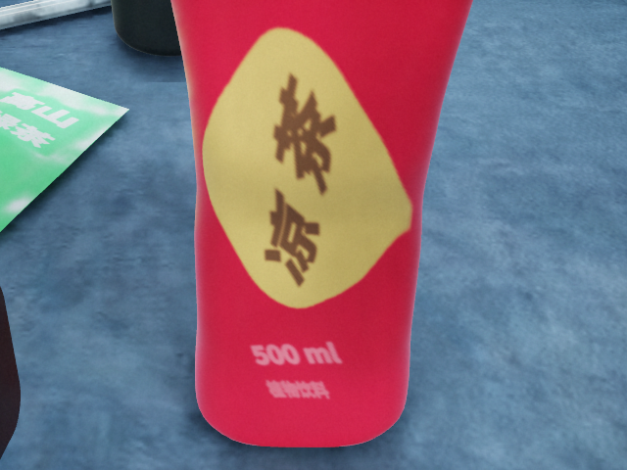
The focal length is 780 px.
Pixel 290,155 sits 15 centimetres from the camera.
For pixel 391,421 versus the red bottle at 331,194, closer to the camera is the red bottle at 331,194.
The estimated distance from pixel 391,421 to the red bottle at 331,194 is 9 centimetres.
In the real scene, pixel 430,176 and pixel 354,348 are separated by 14 centimetres, point to point.
